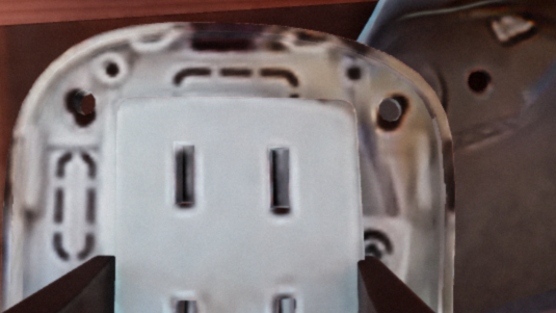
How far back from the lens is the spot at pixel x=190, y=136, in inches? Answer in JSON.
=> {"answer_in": 4.0}
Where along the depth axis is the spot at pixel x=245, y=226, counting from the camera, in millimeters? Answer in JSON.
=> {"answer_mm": 97}
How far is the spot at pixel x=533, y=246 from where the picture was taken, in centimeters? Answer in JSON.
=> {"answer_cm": 19.6}
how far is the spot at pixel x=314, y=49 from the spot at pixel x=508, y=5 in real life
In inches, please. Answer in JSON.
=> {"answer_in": 4.2}
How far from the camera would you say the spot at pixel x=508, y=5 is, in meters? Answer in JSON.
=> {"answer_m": 0.204}
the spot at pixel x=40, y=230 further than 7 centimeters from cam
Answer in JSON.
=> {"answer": true}
